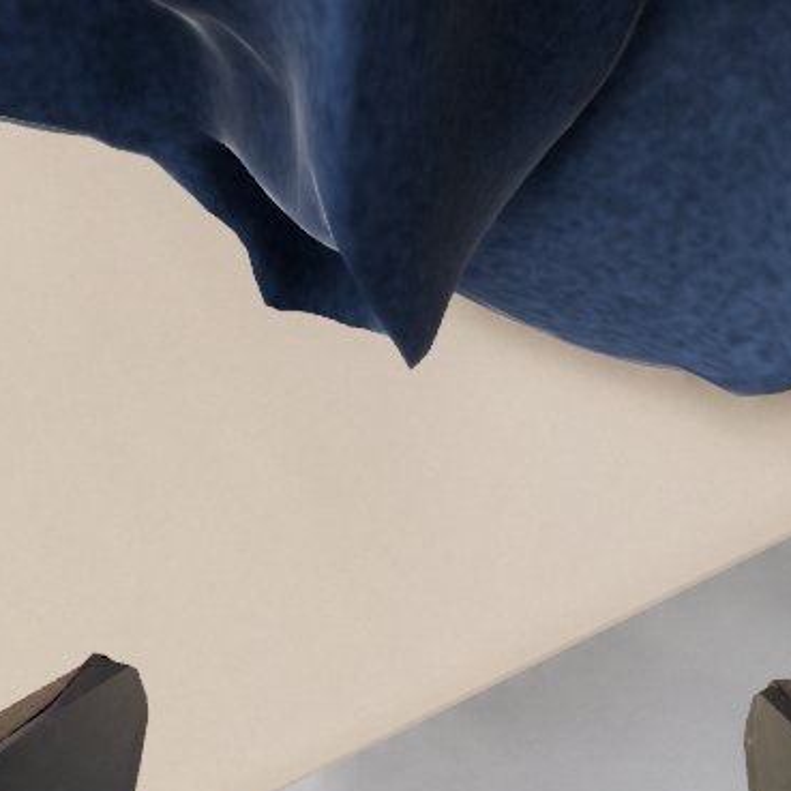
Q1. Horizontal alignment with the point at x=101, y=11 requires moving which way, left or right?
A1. Hmm, left.

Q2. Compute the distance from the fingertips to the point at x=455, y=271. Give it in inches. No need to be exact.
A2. About 4 in from the point at x=455, y=271.

